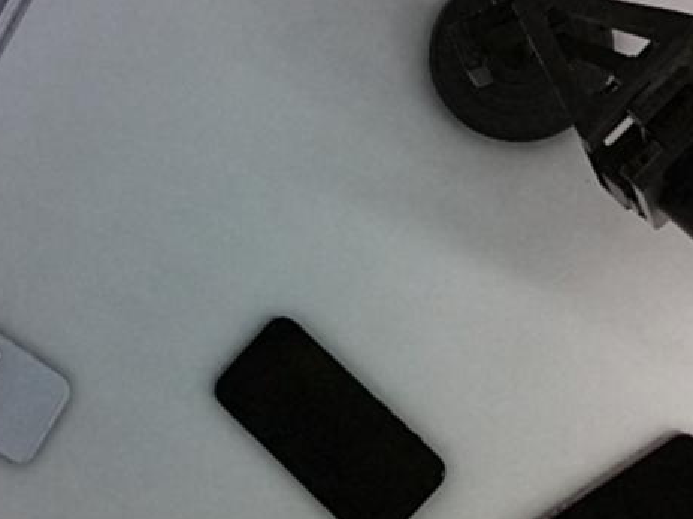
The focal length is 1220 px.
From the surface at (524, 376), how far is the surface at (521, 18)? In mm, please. 290
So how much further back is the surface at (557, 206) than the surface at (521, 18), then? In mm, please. 231
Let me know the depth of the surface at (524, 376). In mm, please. 763
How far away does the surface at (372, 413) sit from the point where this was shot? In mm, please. 764
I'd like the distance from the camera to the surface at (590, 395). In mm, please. 756
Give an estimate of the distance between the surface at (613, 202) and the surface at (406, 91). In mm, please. 147
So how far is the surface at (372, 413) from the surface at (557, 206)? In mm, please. 173
